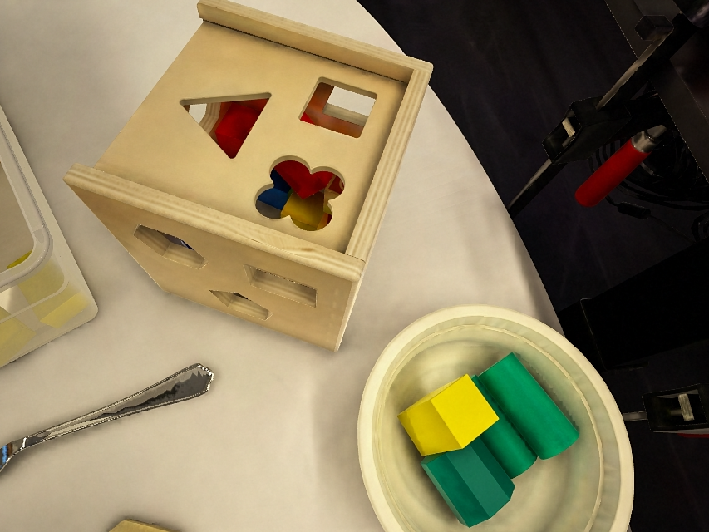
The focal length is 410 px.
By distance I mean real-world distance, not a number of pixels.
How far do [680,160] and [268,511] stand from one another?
1.497ft

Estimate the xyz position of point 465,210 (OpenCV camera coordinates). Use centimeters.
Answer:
(9.7, -4.8, 36.5)

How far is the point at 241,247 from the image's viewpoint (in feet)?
0.60

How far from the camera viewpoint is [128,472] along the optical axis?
10.16 inches

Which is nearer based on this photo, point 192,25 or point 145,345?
point 145,345

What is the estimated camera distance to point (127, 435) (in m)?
0.27

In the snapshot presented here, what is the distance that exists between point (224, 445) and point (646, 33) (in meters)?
0.35

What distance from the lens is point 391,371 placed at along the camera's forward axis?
0.823ft

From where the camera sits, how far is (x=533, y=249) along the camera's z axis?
4.068ft

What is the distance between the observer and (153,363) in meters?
0.29

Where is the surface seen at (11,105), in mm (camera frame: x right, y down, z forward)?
(-306, -142, 360)

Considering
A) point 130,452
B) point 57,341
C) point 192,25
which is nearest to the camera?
point 130,452

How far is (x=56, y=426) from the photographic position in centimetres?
25.5

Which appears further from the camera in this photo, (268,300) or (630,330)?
(630,330)

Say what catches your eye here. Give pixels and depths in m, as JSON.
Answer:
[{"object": "green eight sided block", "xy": [454, 477], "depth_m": 0.241}, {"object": "yellow block", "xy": [452, 419], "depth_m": 0.227}, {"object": "silver utensil", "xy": [185, 383], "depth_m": 0.281}, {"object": "green cylinder", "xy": [517, 381], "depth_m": 0.260}, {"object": "wooden shape sorter box", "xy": [276, 76], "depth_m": 0.231}]

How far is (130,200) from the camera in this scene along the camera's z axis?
178 mm

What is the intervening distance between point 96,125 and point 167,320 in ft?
0.65

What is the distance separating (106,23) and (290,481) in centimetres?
46.1
